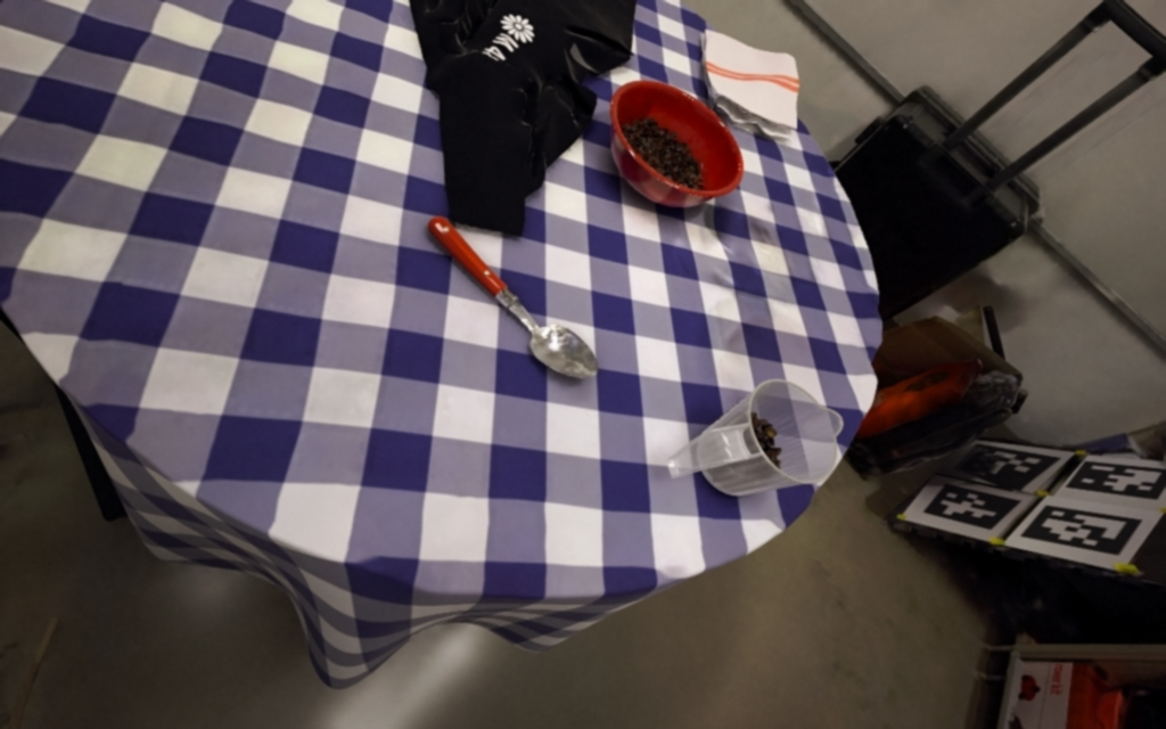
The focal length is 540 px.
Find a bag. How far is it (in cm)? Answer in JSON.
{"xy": [881, 440], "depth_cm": 147.2}
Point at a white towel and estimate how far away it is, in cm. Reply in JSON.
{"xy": [753, 78], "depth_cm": 75.9}
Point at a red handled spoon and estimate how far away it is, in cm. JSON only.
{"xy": [577, 355], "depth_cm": 45.5}
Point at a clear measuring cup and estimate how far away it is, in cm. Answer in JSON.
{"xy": [798, 414], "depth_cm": 45.0}
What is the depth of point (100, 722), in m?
0.775
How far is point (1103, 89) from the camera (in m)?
1.219
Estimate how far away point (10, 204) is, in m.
0.350
